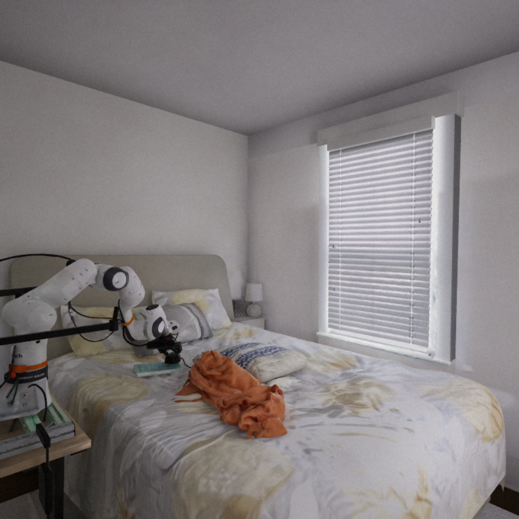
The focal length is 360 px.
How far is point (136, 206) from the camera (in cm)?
289.9
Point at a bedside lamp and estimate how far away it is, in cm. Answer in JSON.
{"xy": [252, 311], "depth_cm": 349.6}
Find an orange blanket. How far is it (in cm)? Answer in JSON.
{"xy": [246, 397], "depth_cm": 142.2}
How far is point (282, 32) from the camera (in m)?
1.909
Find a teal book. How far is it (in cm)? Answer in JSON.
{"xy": [149, 369], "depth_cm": 192.0}
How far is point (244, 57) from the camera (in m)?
2.166
